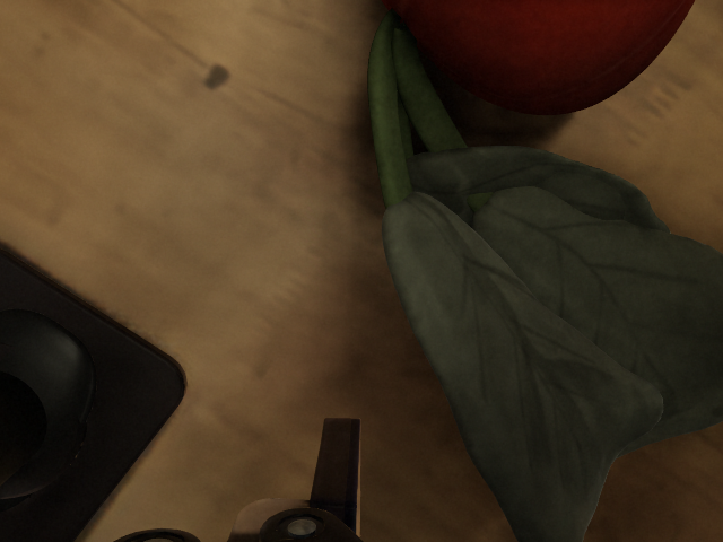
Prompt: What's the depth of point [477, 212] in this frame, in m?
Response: roughly 0.195 m

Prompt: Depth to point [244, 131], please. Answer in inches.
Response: roughly 8.4 in

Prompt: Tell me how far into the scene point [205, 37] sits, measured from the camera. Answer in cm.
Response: roughly 20.9 cm

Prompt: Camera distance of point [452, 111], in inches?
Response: roughly 8.3 in

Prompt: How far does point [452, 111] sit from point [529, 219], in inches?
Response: roughly 1.5 in

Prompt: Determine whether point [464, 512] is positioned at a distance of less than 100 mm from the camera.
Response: no

